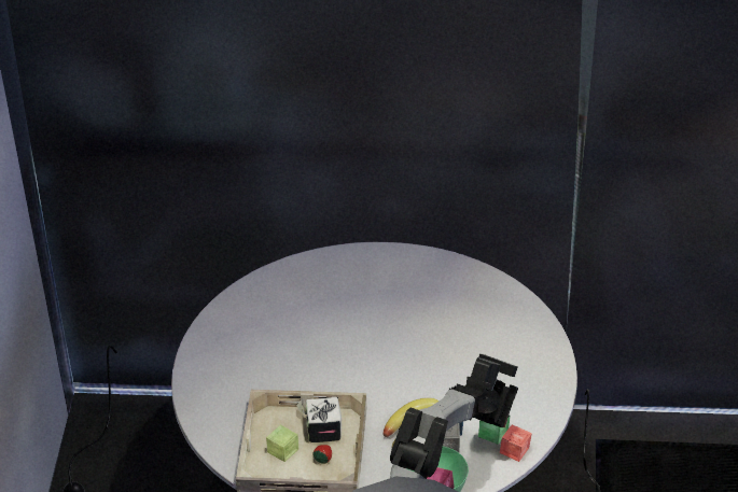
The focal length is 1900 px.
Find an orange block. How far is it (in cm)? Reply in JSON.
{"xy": [512, 443], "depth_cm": 445.6}
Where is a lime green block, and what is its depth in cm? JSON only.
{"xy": [282, 446], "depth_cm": 445.0}
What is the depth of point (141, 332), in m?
5.550
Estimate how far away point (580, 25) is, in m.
4.735
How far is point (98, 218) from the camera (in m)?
5.251
